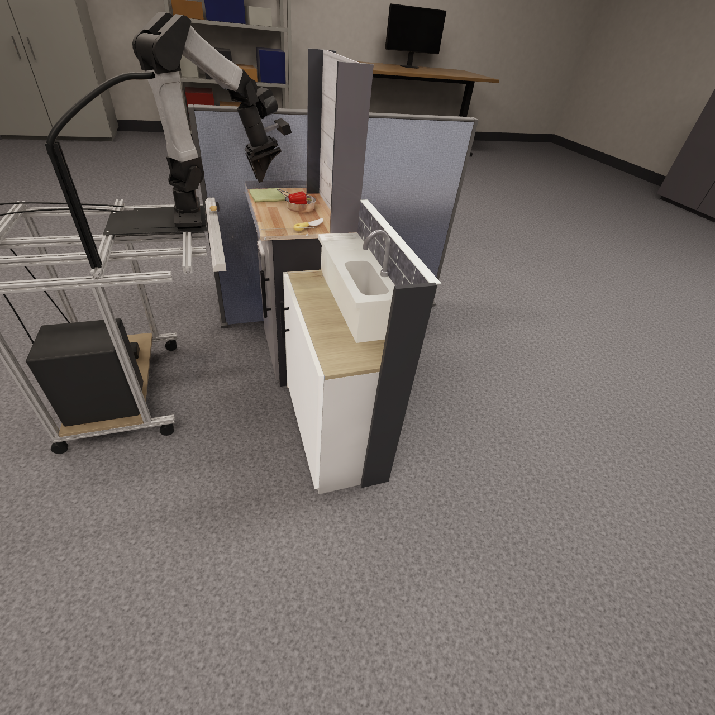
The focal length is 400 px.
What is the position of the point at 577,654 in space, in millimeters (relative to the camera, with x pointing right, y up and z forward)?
(518, -699, 945)

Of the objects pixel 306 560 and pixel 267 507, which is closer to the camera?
pixel 306 560

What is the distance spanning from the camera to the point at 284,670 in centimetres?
87.3

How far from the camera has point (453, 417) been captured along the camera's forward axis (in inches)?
58.41

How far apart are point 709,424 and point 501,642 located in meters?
1.279

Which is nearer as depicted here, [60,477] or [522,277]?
[60,477]

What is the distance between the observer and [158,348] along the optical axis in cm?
162.6

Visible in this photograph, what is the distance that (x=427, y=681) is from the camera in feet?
2.890

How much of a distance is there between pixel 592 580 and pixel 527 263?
193.0 cm

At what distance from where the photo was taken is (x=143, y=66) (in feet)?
3.080

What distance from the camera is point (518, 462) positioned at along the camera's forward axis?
4.445 feet

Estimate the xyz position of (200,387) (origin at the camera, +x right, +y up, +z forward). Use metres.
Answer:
(-0.579, -0.110, 1.486)

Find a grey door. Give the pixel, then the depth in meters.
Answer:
[268, 268], 1.225 meters

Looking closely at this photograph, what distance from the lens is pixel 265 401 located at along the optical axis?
1460mm

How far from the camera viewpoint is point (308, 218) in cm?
125.6

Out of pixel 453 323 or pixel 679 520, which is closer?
pixel 679 520

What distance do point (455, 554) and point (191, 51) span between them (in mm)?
1443

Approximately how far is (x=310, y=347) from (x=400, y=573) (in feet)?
2.084
